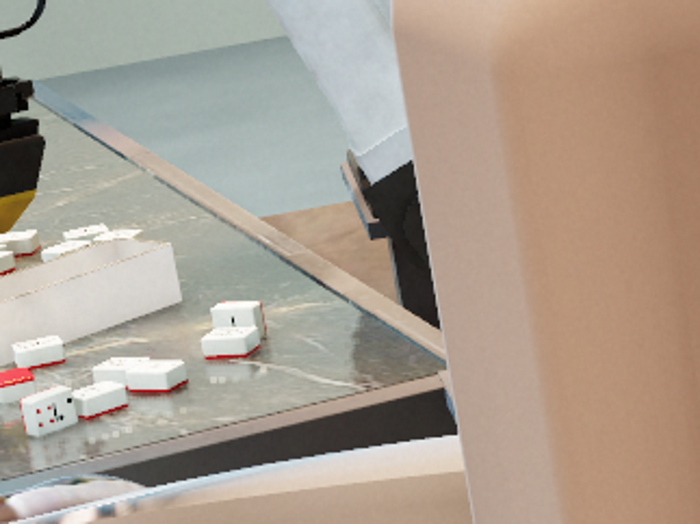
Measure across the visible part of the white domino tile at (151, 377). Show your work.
Actual span ≈ 3.5 cm
Edges: (127, 377), (188, 377)
Span in pixels = 188 − 127 = 61 px
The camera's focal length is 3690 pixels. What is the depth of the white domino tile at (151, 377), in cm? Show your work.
Depth = focal length × actual span ÷ span in pixels = 3690 × 3.5 ÷ 61 = 211.7 cm
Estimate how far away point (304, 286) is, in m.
2.34
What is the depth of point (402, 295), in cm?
257.8
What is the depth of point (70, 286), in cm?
228.9
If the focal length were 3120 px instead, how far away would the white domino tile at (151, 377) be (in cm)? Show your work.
Depth = focal length × actual span ÷ span in pixels = 3120 × 3.5 ÷ 61 = 179.0 cm
